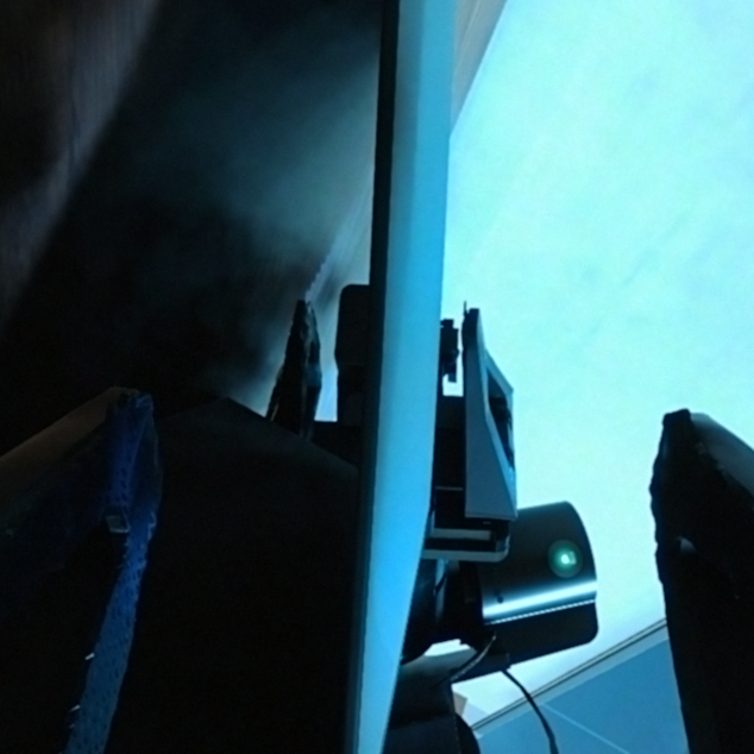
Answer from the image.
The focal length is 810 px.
Q: Is the spot at pixel <133, 228> on the gripper's right or left side?
A: Left.
Q: Is the spot at pixel <551, 8> on the gripper's right or left side?
A: Right.
Q: How far are the fingers' ends from the spot at pixel <446, 519>?
A: 23.7cm.
